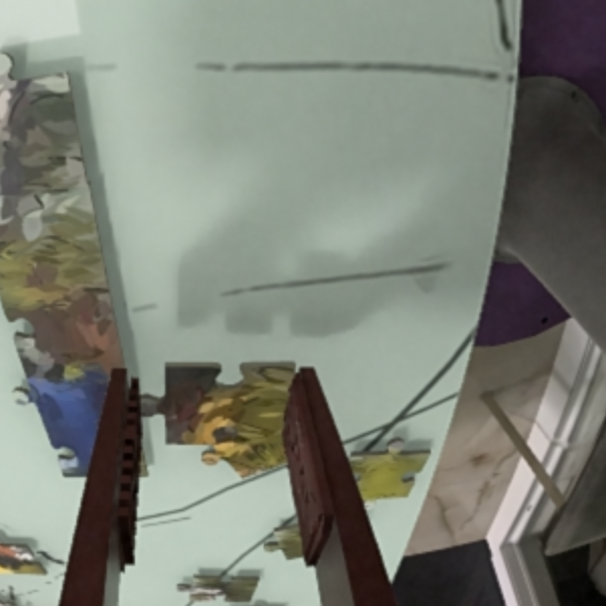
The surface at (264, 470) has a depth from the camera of 18.8 centimetres.
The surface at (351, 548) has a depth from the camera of 9.5 centimetres.
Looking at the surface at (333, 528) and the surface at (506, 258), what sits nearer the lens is the surface at (333, 528).
